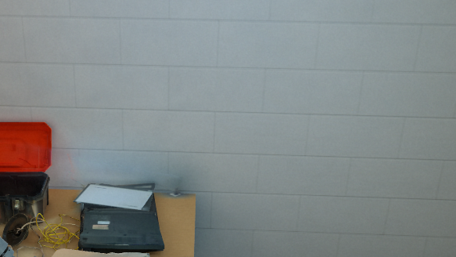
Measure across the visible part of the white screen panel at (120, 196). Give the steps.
Real size ≈ 30.6 cm
Edges: (80, 192), (147, 200)
Size in the image = √((147 - 80)² + (200 - 192)²) = 67 px
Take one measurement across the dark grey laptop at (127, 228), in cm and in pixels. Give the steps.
Real size ≈ 30.6 cm
Edges: (80, 228), (159, 228)
Size in the image = 159 - 80 = 79 px
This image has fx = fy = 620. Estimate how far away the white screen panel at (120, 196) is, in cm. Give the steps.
Distance = focal length × real size / size in the image = 620 × 30.6 / 67 = 283.2 cm
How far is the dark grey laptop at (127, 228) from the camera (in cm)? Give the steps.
Distance = focal length × real size / size in the image = 620 × 30.6 / 79 = 240.2 cm
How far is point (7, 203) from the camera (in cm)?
253.0
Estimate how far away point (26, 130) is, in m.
2.75
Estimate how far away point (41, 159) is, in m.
2.76
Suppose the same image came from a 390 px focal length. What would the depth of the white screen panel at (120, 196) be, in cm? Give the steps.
Distance = focal length × real size / size in the image = 390 × 30.6 / 67 = 178.1 cm
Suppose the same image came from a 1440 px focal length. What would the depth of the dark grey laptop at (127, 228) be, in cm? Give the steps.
Distance = focal length × real size / size in the image = 1440 × 30.6 / 79 = 557.8 cm
